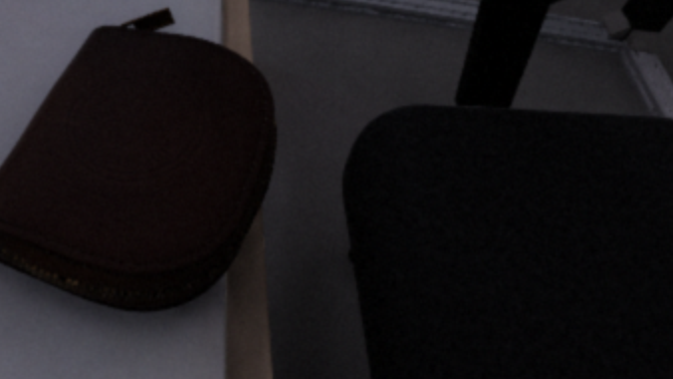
The image puts the surface at (227, 164) at a depth of 20.1 cm.
The brown leather wallet at (164, 170) sits 19.3 cm from the camera.
A string stretched from the surface at (186, 172) to the brown leather wallet at (164, 170) would measure 0.7 cm.
The surface at (227, 164) lies at a distance from the surface at (40, 262) of about 6.6 cm.
